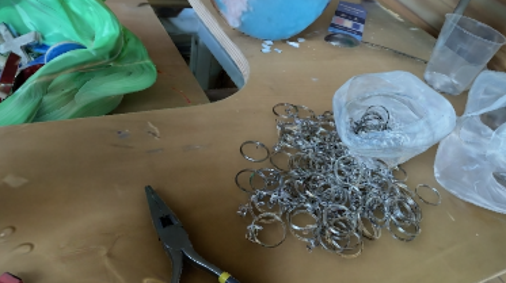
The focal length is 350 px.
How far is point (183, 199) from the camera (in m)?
0.238
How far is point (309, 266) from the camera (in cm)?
23.0
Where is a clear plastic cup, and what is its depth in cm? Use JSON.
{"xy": [456, 61], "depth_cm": 43.9}
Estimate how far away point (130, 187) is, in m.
0.233
